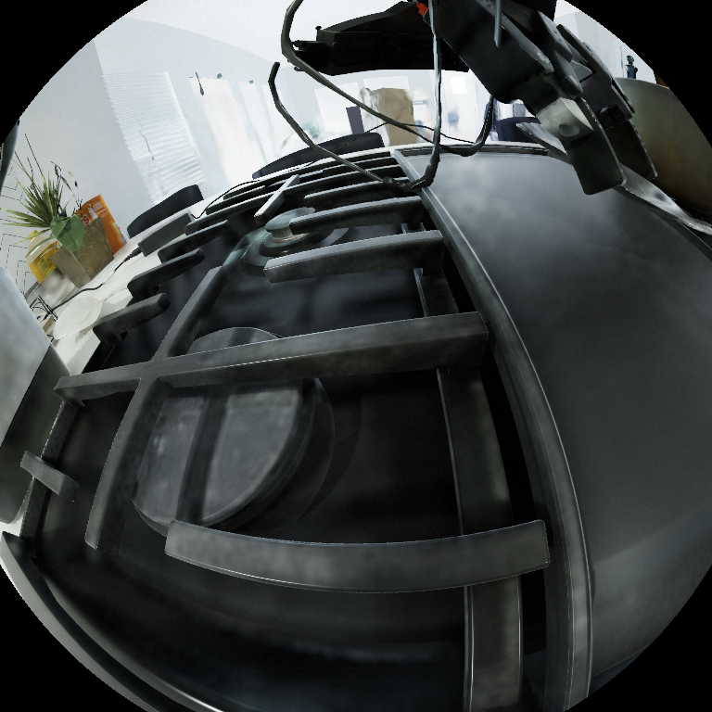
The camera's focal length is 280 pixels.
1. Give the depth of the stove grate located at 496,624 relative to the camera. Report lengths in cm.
Somewhere near 3.9 centimetres.
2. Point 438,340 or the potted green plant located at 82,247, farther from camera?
My answer is the potted green plant located at 82,247.
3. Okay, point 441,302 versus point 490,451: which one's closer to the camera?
Point 490,451 is closer.
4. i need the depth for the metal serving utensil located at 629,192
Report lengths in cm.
Depth: 6.1 centimetres.
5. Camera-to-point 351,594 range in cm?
Roughly 8.2 centimetres.
